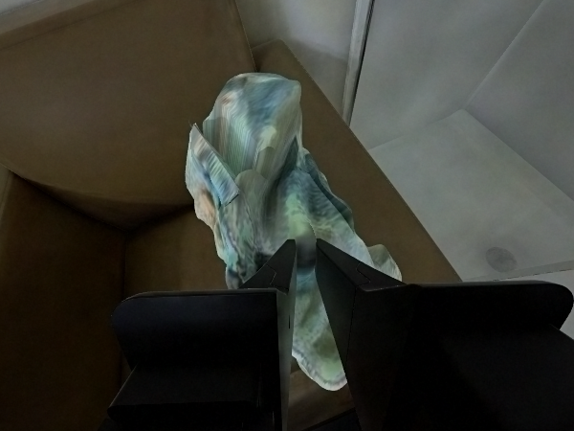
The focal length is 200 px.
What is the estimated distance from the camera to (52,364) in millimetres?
357

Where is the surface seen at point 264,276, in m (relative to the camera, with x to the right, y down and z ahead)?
(-0.007, 0.020, 0.064)

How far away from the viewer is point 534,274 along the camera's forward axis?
0.438 m

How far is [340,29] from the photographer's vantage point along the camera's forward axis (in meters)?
0.604

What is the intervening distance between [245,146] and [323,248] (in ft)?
0.238

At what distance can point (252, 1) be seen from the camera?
483mm

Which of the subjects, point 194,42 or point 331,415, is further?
point 331,415

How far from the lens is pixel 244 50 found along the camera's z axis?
0.414 metres

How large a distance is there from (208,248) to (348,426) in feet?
2.350

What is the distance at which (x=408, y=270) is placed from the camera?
0.252 m

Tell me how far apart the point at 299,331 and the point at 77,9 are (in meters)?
0.571

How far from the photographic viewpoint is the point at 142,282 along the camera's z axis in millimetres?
542

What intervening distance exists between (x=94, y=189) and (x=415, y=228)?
26.50 inches

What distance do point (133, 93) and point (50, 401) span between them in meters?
0.559

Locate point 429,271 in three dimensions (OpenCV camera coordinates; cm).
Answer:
(17.6, 7.0, 24.9)

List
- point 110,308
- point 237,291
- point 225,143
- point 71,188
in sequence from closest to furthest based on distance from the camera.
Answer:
point 237,291
point 225,143
point 71,188
point 110,308

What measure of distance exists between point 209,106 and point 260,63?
0.159 meters

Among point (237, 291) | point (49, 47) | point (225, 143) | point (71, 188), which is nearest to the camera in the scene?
point (237, 291)

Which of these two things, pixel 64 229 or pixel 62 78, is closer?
pixel 62 78

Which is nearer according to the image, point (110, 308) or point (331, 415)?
point (110, 308)

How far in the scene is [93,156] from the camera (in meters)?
0.428

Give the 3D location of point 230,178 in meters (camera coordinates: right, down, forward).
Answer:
(-0.030, -0.019, 0.106)

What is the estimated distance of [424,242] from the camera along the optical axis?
26.3 cm
